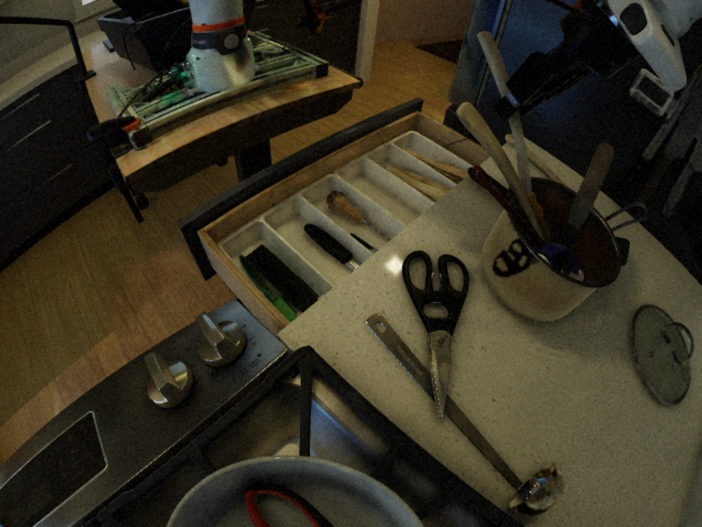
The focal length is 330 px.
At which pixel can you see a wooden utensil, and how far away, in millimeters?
(493, 149), 323 millimeters

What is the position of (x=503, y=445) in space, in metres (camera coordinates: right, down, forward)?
(0.160, 0.191, 0.286)

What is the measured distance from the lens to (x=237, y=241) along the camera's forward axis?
568 mm

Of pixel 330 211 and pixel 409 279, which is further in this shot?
pixel 330 211

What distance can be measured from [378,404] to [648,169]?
67.8cm

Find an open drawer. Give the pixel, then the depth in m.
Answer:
(228, 207), 0.528 m

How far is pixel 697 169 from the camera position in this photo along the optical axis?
35.9 cm

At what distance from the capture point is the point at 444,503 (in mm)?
215

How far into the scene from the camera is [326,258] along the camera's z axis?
1.957 ft

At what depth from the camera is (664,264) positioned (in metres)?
0.465

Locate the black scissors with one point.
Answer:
(441, 345)

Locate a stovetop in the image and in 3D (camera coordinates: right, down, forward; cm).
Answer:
[110,518], at (-21.0, 22.2, 17.1)

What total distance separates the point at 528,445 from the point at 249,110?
0.756m

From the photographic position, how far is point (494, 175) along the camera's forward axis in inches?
21.26

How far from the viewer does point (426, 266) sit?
15.82 inches

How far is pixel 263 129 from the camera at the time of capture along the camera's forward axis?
2.253 feet

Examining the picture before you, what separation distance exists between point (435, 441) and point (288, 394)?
152mm

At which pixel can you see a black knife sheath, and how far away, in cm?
(282, 279), 54.4 cm

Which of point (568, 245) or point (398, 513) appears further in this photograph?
point (568, 245)

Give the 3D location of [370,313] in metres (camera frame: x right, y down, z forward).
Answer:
(0.022, 0.056, 0.367)

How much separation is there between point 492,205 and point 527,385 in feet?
0.943

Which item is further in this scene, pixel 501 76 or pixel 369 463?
pixel 501 76
